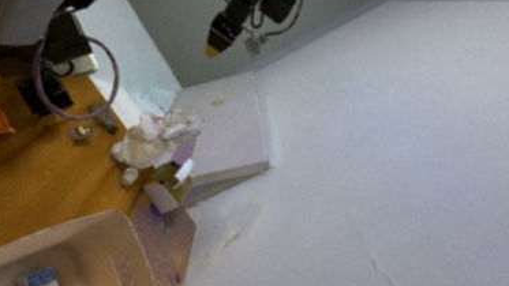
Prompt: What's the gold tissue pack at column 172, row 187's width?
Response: 11.4 centimeters

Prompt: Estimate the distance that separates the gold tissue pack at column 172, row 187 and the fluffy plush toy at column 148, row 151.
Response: 13.5 centimeters

